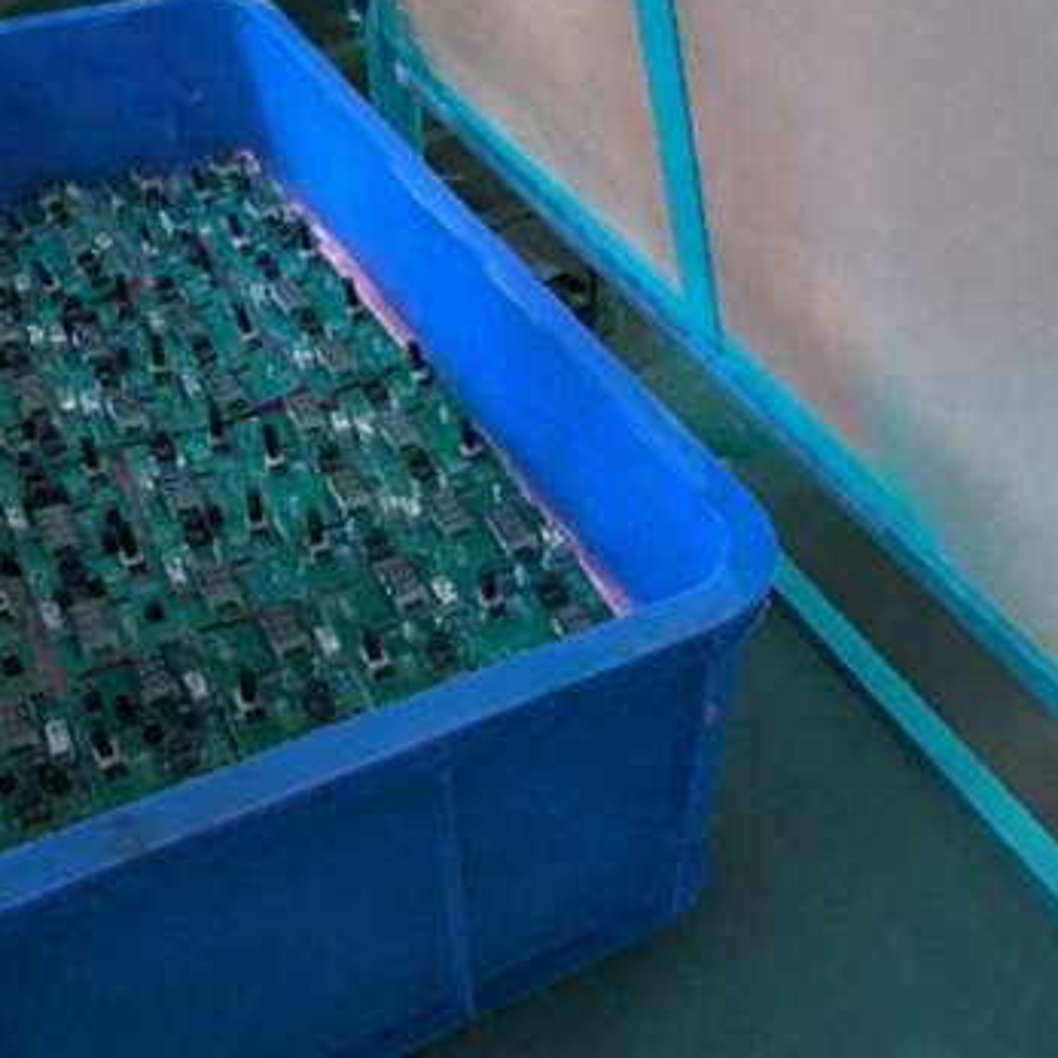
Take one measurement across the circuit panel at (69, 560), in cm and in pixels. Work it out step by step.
Real size ≈ 5.0 cm
Endpoints: (27, 575), (143, 534)
Size in the image = √((143 − 27)² + (575 − 534)²) = 123 px
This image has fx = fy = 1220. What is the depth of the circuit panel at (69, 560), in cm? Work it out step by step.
Distance from the camera = focal length × real size / size in the image = 1220 × 5.0 / 123 = 49.6 cm
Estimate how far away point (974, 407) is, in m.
0.435
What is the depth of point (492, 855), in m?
0.433
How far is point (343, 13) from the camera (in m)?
1.275
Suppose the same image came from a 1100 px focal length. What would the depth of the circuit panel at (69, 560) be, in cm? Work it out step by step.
Distance from the camera = focal length × real size / size in the image = 1100 × 5.0 / 123 = 44.7 cm
